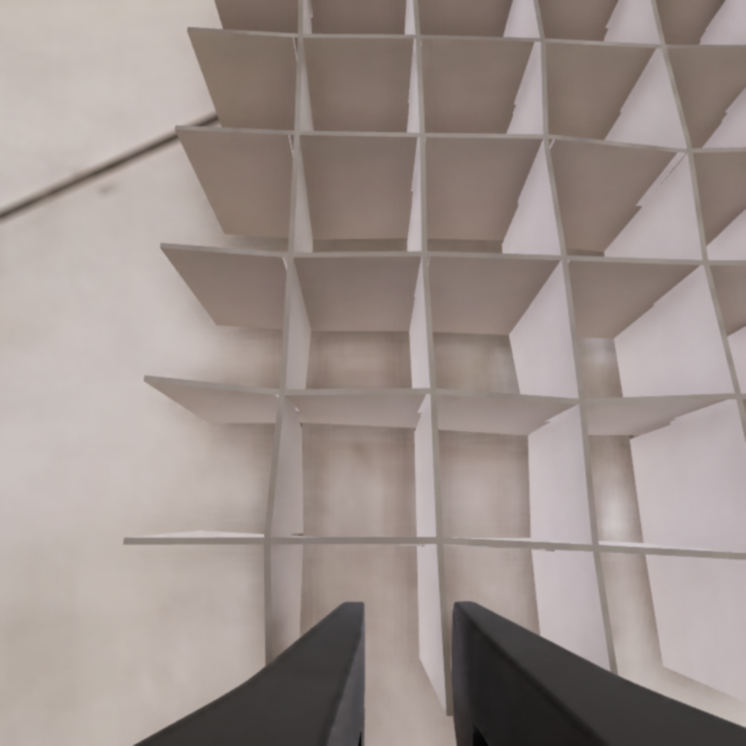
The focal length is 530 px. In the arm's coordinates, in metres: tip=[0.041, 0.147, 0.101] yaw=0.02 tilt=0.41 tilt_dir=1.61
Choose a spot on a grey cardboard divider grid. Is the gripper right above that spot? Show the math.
Grey cardboard divider grid: at (391, 134)
Going straight down, the gripper lands at: (399, 613)
Offset right in the picture ≈ -0.002 m
Offset up in the picture ≈ 0.072 m
Picture right, in the arm's axes = (cos(yaw), sin(yaw)) = (cos(0.02), sin(0.02)) = (1.000, 0.020)
Picture up, in the arm's axes = (-sin(yaw), cos(yaw)) = (-0.020, 1.000)
Move = offset right · picture right + offset up · picture up = -0.002 · (1.000, 0.020) + 0.072 · (-0.020, 1.000) = (-0.003, 0.072) m
New position = tip + move = (0.041, 0.147) + (-0.003, 0.072) = (0.038, 0.219) m
Length of the move = √((-0.003)² + 0.072²) = 0.072 m
Lined up (within 0.02 m)? 0.072 ≥ 0.02, so no
